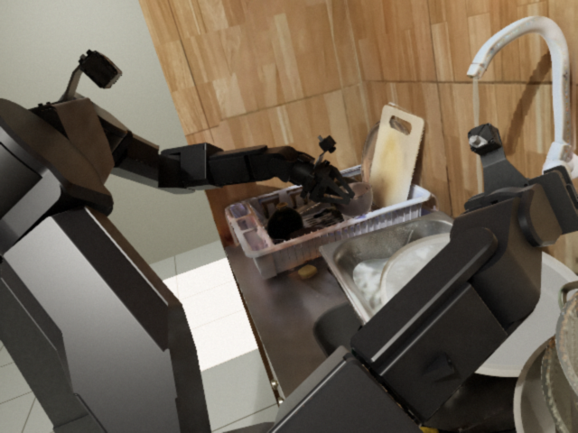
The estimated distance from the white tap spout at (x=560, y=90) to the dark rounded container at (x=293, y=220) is 738 mm.
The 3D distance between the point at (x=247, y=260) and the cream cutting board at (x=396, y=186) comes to 471 mm.
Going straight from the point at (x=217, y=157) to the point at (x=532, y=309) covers 806 mm.
